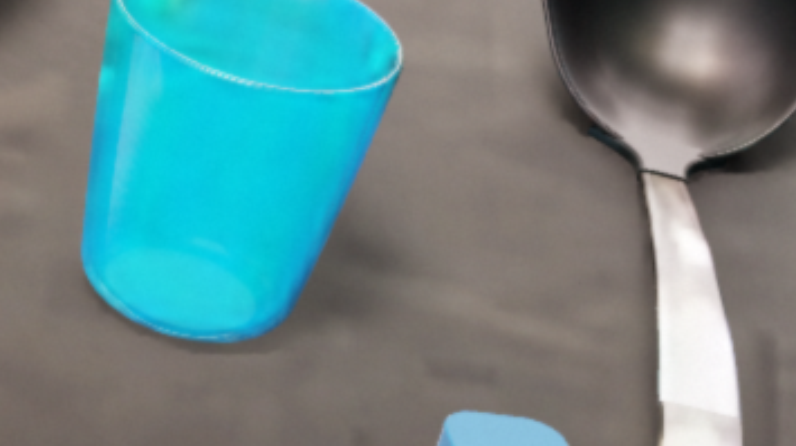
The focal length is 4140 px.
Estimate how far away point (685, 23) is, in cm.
127.0
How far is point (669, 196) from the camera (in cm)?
119.1
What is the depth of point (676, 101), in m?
1.259
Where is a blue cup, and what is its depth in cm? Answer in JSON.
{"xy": [276, 124], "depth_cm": 101.9}
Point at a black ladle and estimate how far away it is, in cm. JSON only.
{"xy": [691, 14], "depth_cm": 127.0}
